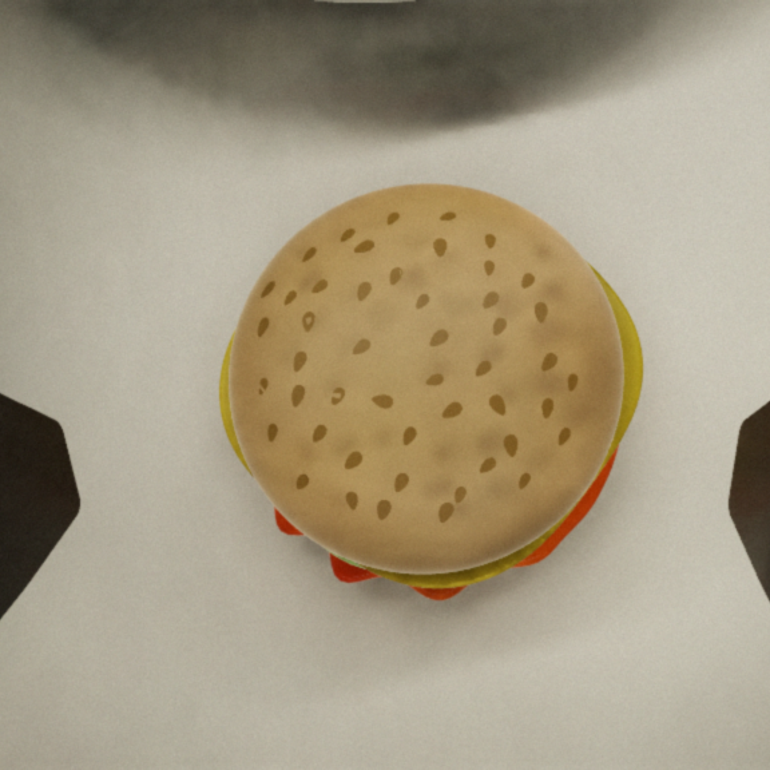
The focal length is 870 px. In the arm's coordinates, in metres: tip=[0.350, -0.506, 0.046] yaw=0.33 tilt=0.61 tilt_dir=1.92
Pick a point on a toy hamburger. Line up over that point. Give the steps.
Toy hamburger: at (499, 385)
Spot straight below the gripper: (423, 472)
Gap right in the picture ≈ 0.012 m
Gap up in the picture ≈ 0.013 m
Picture right, in the arm's axes = (cos(yaw), sin(yaw)) = (cos(0.33), sin(0.33)) = (0.946, 0.324)
Picture up, in the arm's axes = (-sin(yaw), cos(yaw)) = (-0.324, 0.946)
Move = gap right × picture right + gap up × picture up = 0.012 × (0.946, 0.324) + 0.013 × (-0.324, 0.946) = (0.007, 0.016) m
New position = tip + move = (0.350, -0.506) + (0.007, 0.016) = (0.357, -0.490) m
Length of the move = √(0.007² + 0.016²) = 0.017 m
Lined up already (within 0.02 m)? 0.017 < 0.02, so yes
